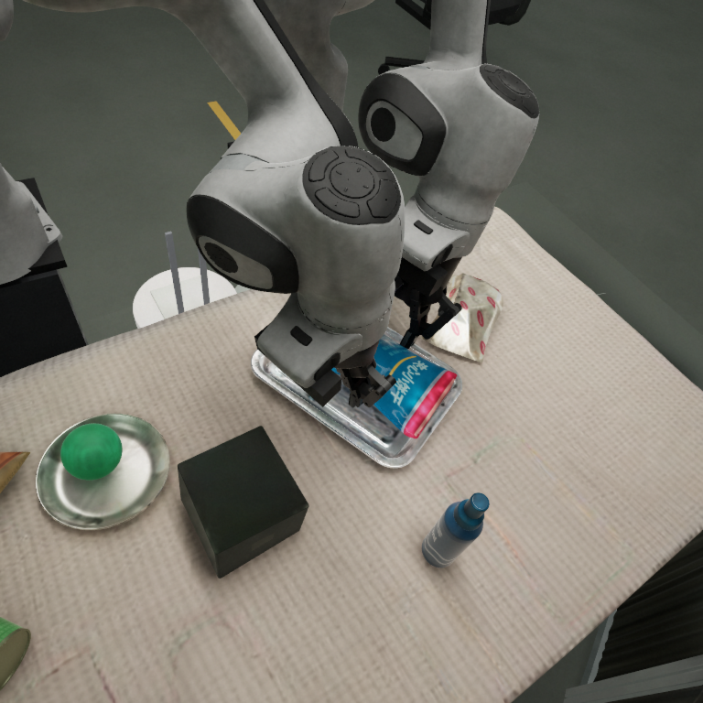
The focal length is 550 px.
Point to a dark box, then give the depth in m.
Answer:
(267,506), 0.548 m

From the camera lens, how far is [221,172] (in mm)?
426

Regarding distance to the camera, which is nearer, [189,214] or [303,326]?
[189,214]

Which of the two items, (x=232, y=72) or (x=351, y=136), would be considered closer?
(x=232, y=72)

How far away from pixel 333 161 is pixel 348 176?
0.049ft

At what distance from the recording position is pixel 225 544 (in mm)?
520

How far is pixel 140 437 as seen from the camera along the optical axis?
659 mm

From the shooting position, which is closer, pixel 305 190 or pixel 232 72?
pixel 305 190

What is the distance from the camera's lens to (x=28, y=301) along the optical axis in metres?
0.807

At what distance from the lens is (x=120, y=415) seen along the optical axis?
65.9 cm

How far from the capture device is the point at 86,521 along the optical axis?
59.1cm

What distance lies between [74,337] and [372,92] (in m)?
0.637

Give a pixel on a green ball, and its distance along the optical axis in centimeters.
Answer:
(98, 444), 58.5 centimeters

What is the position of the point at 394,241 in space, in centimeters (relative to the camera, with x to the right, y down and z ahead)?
(3.1, -8.0, 40.0)

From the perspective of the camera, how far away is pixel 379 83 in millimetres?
552

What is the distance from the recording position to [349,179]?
38.2 centimetres

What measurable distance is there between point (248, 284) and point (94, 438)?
275 mm

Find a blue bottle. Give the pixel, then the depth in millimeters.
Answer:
(445,539), 560 millimeters

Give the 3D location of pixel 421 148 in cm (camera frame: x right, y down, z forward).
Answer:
(6.9, -20.1, 54.4)

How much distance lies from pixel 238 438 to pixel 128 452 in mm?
156
